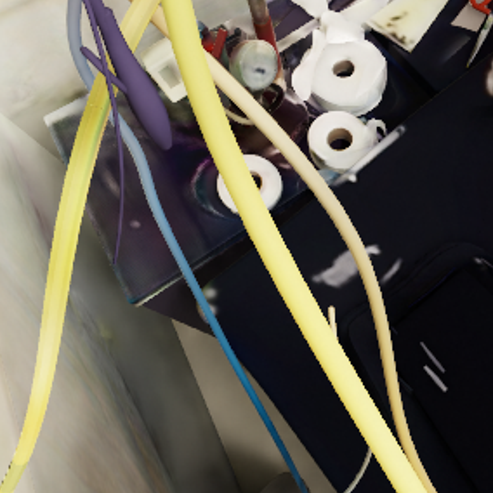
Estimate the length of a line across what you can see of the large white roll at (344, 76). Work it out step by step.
Real size ≈ 11.0 cm
Endpoints: (314, 75), (386, 79)
Size in pixels = √((386 - 314)² + (79 - 75)²) = 72 px
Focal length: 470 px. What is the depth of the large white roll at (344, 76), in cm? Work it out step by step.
Depth = focal length × real size / size in pixels = 470 × 11.0 / 72 = 71.8 cm
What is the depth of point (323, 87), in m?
0.71
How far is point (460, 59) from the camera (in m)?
0.71
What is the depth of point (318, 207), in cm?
62.0
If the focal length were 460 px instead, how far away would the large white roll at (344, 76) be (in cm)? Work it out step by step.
Depth = focal length × real size / size in pixels = 460 × 11.0 / 72 = 70.3 cm
